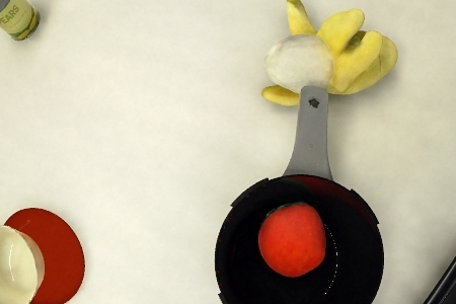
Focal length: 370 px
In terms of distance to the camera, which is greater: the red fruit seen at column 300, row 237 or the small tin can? the small tin can
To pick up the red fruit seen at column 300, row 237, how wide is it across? 51 mm
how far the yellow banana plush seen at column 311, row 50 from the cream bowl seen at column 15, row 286 351 mm
